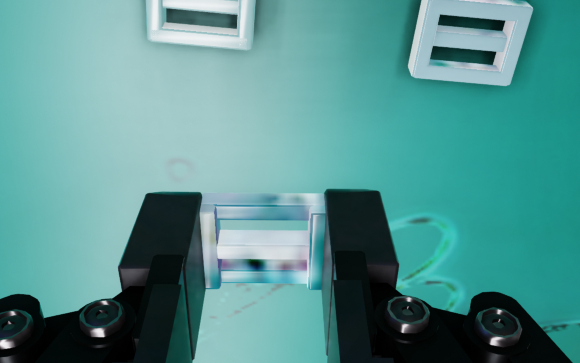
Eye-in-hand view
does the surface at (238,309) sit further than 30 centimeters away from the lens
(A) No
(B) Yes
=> A
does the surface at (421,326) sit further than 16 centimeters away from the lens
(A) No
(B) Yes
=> A
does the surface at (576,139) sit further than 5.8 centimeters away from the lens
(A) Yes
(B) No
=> A
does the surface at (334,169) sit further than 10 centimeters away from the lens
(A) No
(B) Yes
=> B
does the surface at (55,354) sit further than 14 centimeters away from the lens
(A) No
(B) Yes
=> A
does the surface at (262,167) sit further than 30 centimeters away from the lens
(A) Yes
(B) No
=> B
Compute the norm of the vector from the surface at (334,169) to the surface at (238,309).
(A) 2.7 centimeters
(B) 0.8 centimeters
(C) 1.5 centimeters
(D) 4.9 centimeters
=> D
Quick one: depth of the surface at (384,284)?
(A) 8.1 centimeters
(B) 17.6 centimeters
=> A
